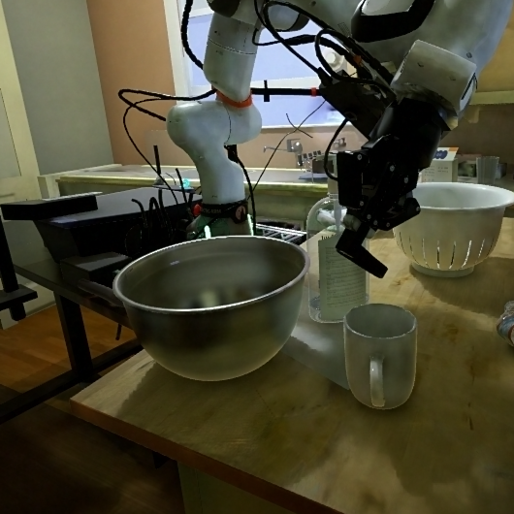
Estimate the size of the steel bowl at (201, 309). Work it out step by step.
True span: about 20.9 cm
Edge pixels: (131, 325), (303, 291)
Span in pixels = sqrt((303 - 131)^2 + (325 - 291)^2) = 175 px
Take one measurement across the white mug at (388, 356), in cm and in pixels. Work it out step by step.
True span: about 7.8 cm
Edge pixels: (345, 356), (416, 356)
Span in pixels = 416 - 345 = 71 px
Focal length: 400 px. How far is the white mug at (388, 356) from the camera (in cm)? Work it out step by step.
Distance from the camera = focal length * true span / span in pixels = 400 * 7.8 / 71 = 43.9 cm
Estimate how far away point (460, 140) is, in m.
2.057
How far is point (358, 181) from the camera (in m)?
0.410
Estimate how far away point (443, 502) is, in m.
0.353
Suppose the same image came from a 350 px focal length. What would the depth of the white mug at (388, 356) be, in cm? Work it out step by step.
Distance from the camera = focal length * true span / span in pixels = 350 * 7.8 / 71 = 38.5 cm
